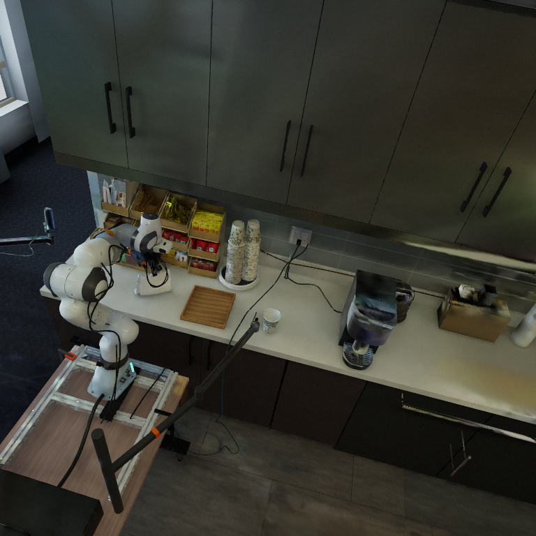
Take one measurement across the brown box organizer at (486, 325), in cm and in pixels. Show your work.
Real size: about 20.9 cm
Edges: (469, 336), (478, 300)
Size in the image = sqrt((478 - 469)^2 + (336 - 300)^2) = 37 px
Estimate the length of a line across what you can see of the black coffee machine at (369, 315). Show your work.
Real size: about 39.9 cm
Edges: (361, 354), (379, 274)
Size in the image = sqrt((379 - 361)^2 + (354 - 274)^2) = 82 px
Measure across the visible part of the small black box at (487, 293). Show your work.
Real size: about 11.1 cm
Edges: (481, 304), (492, 286)
Size in the image = sqrt((492 - 481)^2 + (304 - 286)^2) = 21 px
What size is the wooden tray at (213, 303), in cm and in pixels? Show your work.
Real size: about 20.7 cm
Edges: (189, 302), (228, 310)
Size in the image = sqrt((228 - 189)^2 + (310 - 302)^2) = 40 px
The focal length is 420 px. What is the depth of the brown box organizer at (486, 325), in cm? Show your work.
Depth = focal length * real size / size in the image = 420 * 20.9 / 37 = 237.2 cm
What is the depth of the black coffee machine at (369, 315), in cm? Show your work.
Depth = focal length * real size / size in the image = 420 * 39.9 / 82 = 204.4 cm
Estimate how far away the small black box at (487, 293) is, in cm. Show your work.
Depth = focal length * real size / size in the image = 420 * 11.1 / 21 = 222.0 cm
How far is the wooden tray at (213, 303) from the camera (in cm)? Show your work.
Depth = focal length * real size / size in the image = 420 * 20.7 / 40 = 217.3 cm
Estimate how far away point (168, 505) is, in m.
2.270
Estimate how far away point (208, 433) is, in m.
2.600
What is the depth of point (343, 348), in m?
2.069
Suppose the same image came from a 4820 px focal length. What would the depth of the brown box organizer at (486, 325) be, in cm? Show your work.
Depth = focal length * real size / size in the image = 4820 * 20.9 / 37 = 2722.6 cm
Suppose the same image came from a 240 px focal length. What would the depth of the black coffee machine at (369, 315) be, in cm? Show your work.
Depth = focal length * real size / size in the image = 240 * 39.9 / 82 = 116.8 cm
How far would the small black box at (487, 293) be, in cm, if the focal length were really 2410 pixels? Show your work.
Depth = focal length * real size / size in the image = 2410 * 11.1 / 21 = 1273.9 cm
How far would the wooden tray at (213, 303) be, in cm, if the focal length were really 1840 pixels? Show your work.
Depth = focal length * real size / size in the image = 1840 * 20.7 / 40 = 952.2 cm
